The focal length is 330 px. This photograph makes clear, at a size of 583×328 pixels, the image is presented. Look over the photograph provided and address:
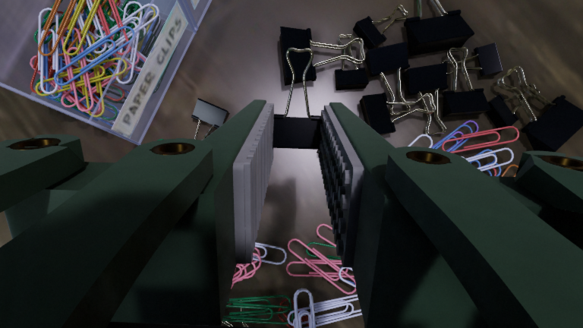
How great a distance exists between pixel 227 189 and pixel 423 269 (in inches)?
1.27

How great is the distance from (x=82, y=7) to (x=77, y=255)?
0.668ft

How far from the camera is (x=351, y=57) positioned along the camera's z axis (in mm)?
200

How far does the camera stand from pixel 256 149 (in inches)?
2.65

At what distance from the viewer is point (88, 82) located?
17.0 centimetres

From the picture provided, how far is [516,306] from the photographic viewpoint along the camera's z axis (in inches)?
0.80

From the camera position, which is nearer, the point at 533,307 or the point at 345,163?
the point at 533,307

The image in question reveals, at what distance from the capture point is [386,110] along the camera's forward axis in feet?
0.655

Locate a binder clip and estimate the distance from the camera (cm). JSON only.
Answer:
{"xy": [311, 135], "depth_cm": 12.1}

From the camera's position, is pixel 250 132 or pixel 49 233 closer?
pixel 49 233

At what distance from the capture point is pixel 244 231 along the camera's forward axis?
6.2cm

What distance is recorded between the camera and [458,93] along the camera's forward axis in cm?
20.4

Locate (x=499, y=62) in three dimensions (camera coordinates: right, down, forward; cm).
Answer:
(13.2, -6.4, 20.7)

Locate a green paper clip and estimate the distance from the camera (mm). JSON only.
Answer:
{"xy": [243, 301], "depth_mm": 181}

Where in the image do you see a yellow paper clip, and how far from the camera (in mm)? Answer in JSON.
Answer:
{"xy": [72, 24], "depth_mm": 171}

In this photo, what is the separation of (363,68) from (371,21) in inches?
1.28

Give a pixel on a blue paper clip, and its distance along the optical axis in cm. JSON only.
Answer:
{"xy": [105, 39], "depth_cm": 17.2}

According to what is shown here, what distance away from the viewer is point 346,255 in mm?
64

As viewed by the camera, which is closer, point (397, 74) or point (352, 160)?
point (352, 160)

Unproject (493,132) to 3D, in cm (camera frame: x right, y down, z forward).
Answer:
(12.4, -1.9, 20.0)

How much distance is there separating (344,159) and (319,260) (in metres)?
0.134
